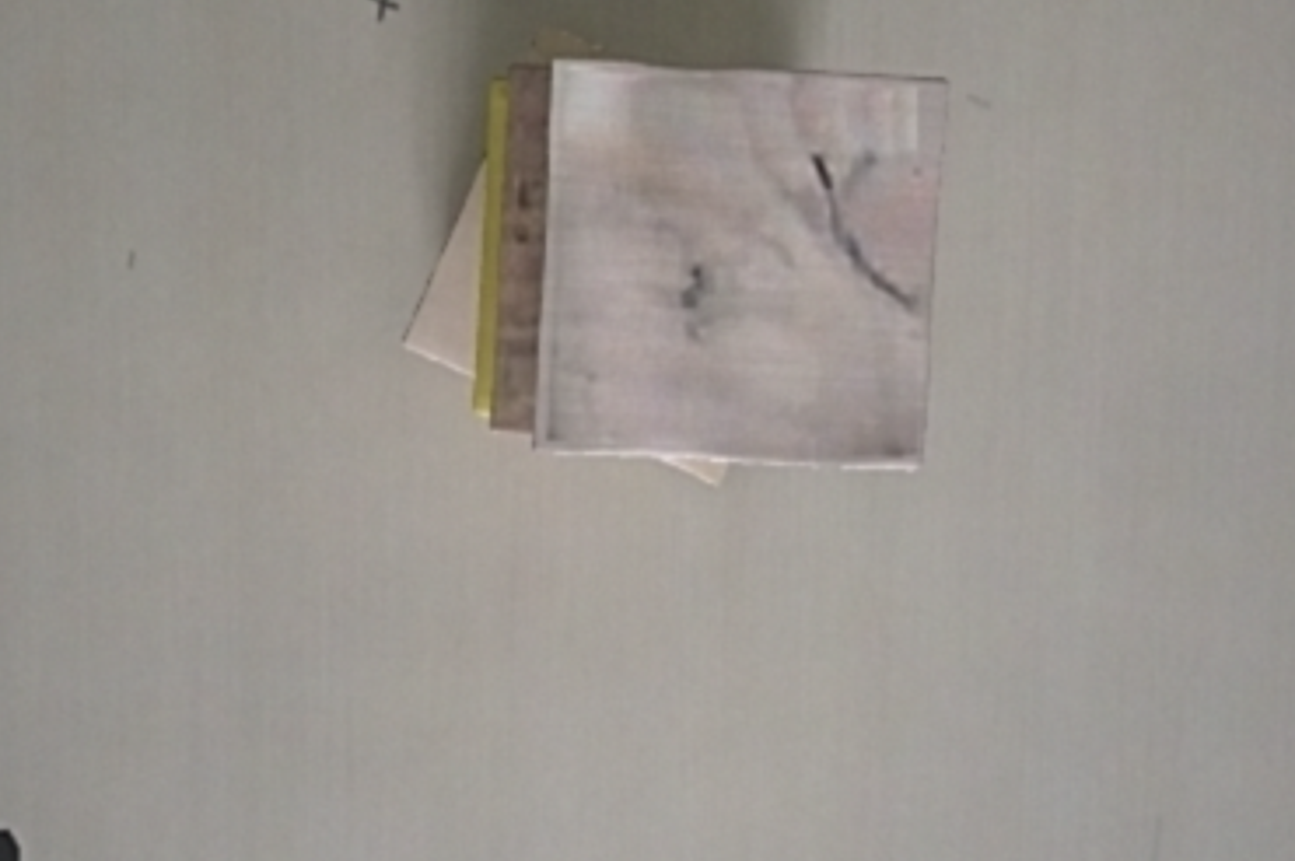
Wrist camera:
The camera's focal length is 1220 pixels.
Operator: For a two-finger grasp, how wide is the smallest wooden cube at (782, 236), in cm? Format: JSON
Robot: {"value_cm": 3.9}
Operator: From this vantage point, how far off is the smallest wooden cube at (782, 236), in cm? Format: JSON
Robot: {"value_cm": 12.2}
